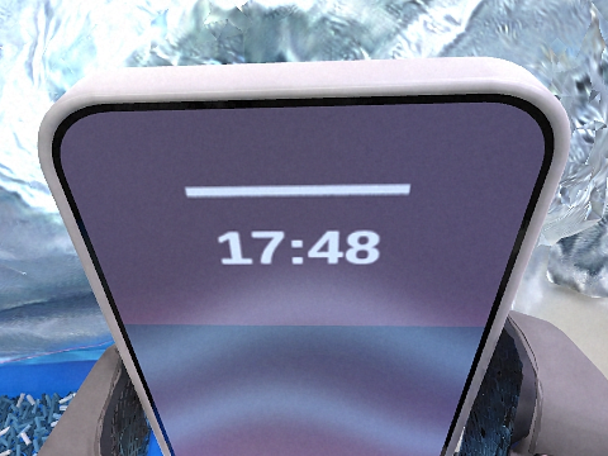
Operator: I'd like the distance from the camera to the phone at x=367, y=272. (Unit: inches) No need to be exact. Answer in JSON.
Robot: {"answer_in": 3}
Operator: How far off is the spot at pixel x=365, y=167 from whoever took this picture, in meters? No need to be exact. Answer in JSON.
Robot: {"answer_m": 0.07}
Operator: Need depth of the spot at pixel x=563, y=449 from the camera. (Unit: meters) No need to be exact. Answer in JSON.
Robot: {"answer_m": 0.08}
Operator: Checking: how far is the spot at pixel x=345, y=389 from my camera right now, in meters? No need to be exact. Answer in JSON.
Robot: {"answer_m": 0.11}
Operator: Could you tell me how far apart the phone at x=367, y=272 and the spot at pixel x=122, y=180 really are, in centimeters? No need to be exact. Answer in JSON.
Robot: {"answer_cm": 5}
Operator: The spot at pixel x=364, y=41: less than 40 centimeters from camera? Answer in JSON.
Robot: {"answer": true}
